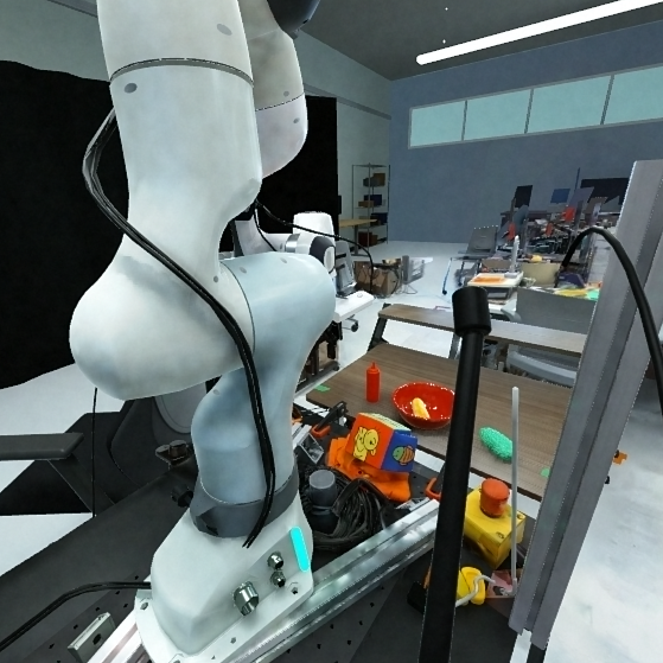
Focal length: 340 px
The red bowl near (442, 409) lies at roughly thirty-four inches from the camera.
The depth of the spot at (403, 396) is thirty-five inches.
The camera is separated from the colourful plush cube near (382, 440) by twenty-three inches.
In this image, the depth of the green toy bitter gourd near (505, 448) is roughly twenty-eight inches.
